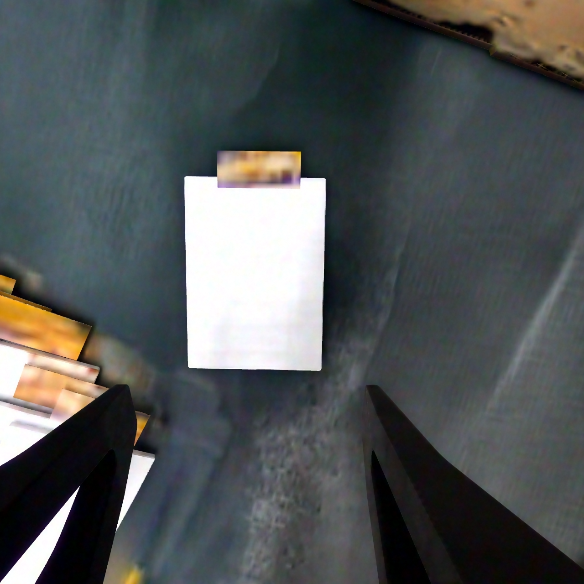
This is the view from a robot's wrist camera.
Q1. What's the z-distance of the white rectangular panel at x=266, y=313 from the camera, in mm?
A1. The depth is 150 mm.

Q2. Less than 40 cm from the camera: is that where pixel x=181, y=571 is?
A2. yes

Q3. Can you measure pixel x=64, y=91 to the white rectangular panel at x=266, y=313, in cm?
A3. Roughly 8.7 cm.

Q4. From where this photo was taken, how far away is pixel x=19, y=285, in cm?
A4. That's 15.3 cm.

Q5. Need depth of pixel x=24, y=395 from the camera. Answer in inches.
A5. It's 5.8 in away.

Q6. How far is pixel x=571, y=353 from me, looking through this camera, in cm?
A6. 15.3 cm.

